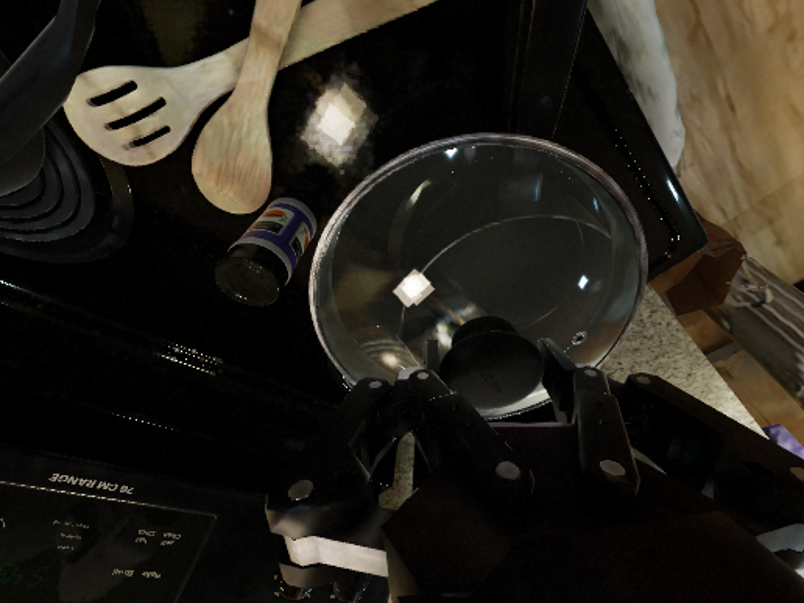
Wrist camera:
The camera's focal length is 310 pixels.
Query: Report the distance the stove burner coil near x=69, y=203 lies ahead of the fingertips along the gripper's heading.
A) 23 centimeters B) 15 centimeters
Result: B
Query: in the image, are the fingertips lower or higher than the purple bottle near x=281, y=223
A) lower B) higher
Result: A
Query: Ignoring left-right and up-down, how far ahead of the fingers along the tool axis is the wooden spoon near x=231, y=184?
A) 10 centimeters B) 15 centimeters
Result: B
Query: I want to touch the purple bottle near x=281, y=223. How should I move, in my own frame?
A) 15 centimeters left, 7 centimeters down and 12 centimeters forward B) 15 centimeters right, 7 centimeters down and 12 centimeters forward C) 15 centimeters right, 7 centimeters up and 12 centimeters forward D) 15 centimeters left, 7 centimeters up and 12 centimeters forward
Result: D
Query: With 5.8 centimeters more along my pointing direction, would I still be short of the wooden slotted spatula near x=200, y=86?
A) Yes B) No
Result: A
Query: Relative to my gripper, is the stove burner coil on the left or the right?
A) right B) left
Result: B
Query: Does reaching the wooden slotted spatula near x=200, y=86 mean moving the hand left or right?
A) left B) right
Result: A
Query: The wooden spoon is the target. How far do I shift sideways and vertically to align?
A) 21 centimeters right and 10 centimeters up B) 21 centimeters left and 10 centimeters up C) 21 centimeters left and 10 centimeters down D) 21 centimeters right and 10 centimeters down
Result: B
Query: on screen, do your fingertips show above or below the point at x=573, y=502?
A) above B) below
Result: A
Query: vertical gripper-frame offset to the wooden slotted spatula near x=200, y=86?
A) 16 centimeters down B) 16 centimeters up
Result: B
